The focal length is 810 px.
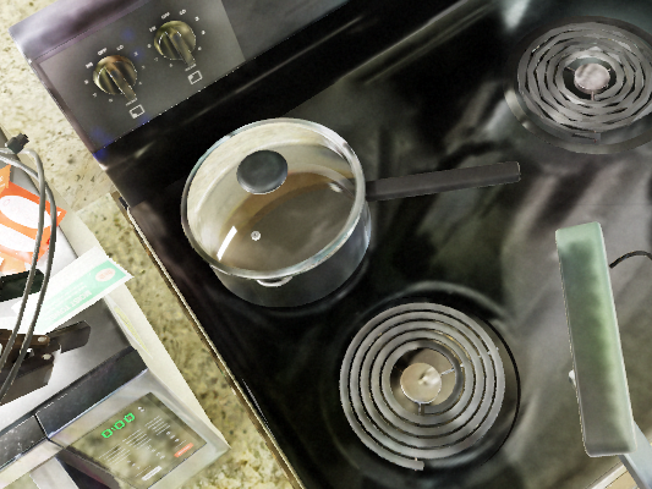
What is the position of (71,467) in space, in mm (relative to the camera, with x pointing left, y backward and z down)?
(218, -697, 191)

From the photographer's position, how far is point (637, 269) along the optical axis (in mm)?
882

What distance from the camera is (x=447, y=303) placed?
898 millimetres

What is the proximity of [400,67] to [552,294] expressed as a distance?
374 mm

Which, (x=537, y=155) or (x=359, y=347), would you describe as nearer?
(x=359, y=347)

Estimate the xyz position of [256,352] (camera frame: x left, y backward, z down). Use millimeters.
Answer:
(78, -906, 121)

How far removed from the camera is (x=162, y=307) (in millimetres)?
1016

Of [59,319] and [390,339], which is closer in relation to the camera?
[59,319]

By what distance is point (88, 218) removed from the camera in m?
1.096

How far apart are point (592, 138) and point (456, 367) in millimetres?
335

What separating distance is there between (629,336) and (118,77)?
1.947ft

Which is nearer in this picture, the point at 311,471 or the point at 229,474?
the point at 311,471

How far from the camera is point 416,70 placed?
3.481 ft

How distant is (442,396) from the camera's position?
0.849 meters

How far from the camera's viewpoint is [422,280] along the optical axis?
91.6 centimetres

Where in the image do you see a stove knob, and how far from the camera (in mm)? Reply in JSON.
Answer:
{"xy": [113, 78], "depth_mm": 808}

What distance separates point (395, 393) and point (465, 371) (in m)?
0.078

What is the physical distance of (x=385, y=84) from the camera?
3.468 feet

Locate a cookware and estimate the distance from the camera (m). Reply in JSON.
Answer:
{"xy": [301, 187], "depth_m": 0.849}

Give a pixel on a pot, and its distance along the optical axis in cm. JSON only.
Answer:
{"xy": [351, 250], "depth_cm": 87.3}
